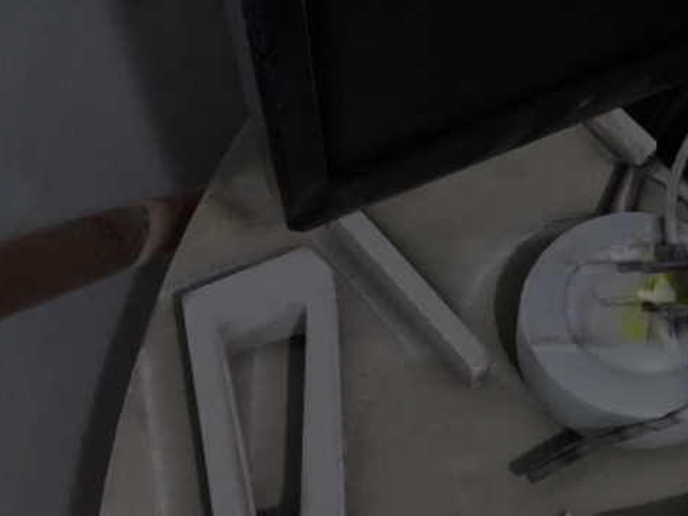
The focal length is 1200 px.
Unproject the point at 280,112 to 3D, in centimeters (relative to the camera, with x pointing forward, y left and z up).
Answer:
(30.9, 1.6, 3.8)

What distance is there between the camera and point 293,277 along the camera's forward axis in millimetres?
418

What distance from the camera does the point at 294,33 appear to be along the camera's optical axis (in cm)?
28.6

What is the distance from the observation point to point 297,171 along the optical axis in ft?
1.101

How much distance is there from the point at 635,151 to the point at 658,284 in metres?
0.072

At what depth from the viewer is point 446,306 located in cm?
41.6

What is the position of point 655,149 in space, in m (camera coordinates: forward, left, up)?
(0.451, -0.118, 0.041)

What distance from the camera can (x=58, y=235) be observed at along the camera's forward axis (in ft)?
1.367

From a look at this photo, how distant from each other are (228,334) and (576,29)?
0.528 ft

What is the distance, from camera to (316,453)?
38.3 centimetres

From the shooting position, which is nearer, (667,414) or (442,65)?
(442,65)

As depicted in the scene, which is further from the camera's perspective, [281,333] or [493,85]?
[281,333]

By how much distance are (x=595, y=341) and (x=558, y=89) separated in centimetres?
8.6

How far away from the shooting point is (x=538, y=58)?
1.133 ft

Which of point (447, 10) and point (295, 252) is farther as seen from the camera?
point (295, 252)

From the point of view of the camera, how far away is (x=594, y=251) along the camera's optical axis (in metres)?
0.412

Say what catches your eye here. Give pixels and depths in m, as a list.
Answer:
- brown wooden strip [17,270]: 0.381 m
- large white bracket [283,281]: 0.417 m

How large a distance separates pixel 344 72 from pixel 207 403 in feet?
0.442
